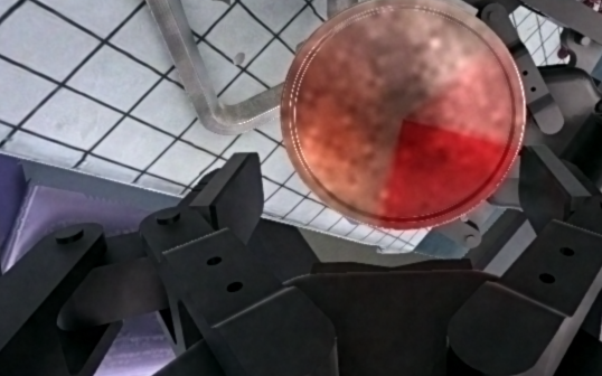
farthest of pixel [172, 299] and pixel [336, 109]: Pixel [336, 109]
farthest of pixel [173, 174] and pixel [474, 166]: Pixel [173, 174]
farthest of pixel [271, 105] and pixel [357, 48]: Pixel [271, 105]
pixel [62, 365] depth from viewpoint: 9.9 centimeters
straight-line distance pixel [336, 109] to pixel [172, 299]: 5.9 centimeters
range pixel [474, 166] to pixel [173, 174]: 32.4 centimeters
